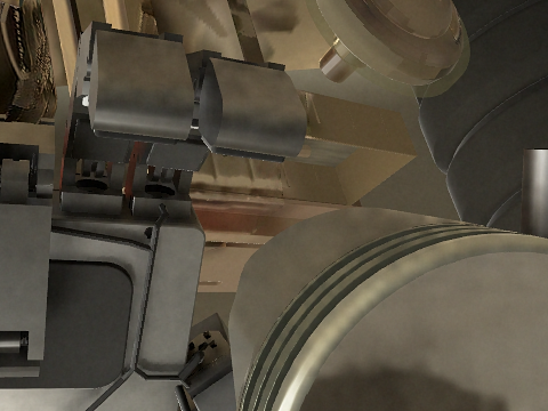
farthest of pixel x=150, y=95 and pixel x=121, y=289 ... Pixel x=121, y=289.
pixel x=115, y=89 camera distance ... 16.7 cm.
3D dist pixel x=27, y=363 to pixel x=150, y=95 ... 13.2 cm.
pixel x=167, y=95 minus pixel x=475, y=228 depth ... 6.2 cm.
